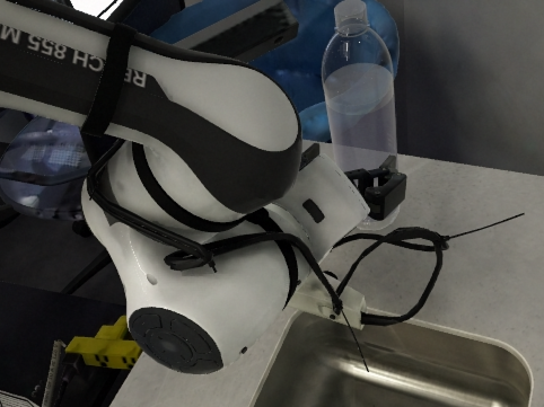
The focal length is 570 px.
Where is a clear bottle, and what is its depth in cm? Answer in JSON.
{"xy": [349, 65], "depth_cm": 53.8}
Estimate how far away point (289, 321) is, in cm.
66.0
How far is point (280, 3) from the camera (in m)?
0.641
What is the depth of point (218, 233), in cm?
42.6
